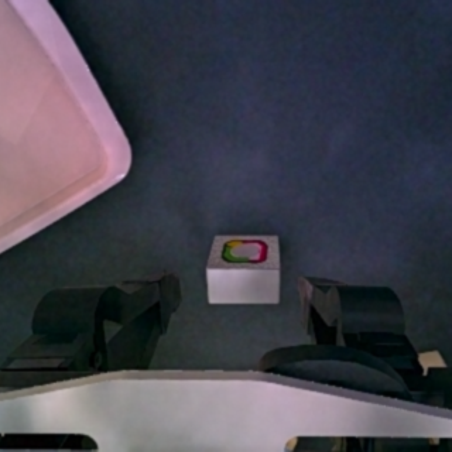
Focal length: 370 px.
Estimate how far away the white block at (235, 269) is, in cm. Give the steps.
Real size ≈ 3.6 cm
Opposite edges: (206, 269), (279, 269)
Size in pixels = 279 − 206 = 73 px
Depth = focal length × real size / size in pixels = 370 × 3.6 / 73 = 18.2 cm
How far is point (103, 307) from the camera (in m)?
0.121
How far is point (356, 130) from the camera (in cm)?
19.5
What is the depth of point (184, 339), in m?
0.254
